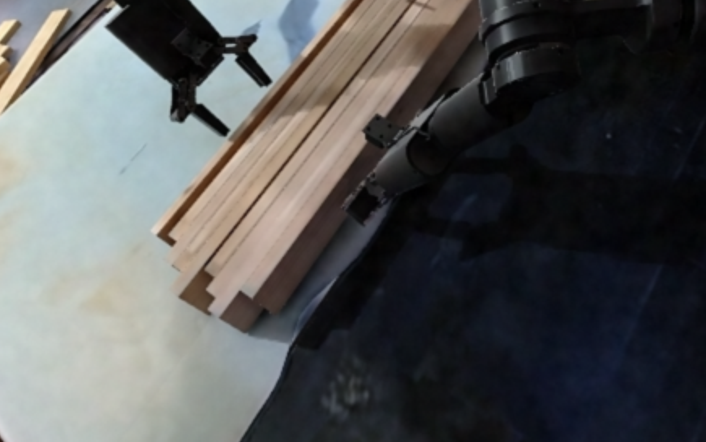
### Please determine whether the tan plank at (237,135) is closer to the camera than point (641,407).
No

### How much distance lies between the tan plank at (237,135) and the wooden plank at (380,70), point to point? I need it in centimetres.
21

### I'm wondering how far point (336,244) is from point (697,73). I need it in centimetres.
49

### Depth reading at the wooden plank at (380,70)? I need it in centimetres.
70

### How far is point (601,277) from point (641,407)? I need it in centimetres.
12

### Out of point (563,138) and point (601,277), which is closer in?
point (601,277)

### In the actual world, point (430,436) is how far from point (563,138)? I need it in centimetres.
37

